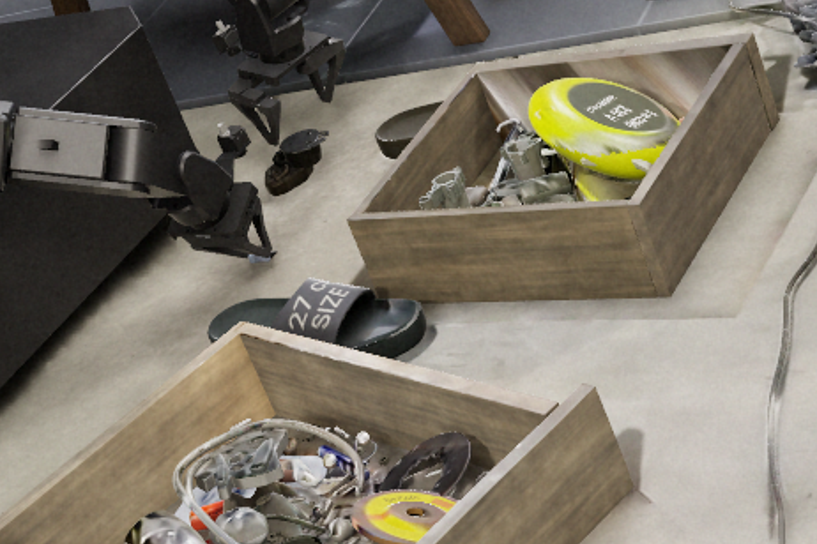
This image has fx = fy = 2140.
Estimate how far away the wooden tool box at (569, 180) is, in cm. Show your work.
Real size: about 41.2 cm
Edges: (359, 204), (752, 160)
Apparent size = sqrt((752 - 359)^2 + (204 - 160)^2) = 395 px
Distance from the camera = focal length * real size / apparent size = 2140 * 41.2 / 395 = 223.2 cm
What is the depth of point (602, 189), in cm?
221.7
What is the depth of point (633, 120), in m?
2.235
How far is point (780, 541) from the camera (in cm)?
170.2
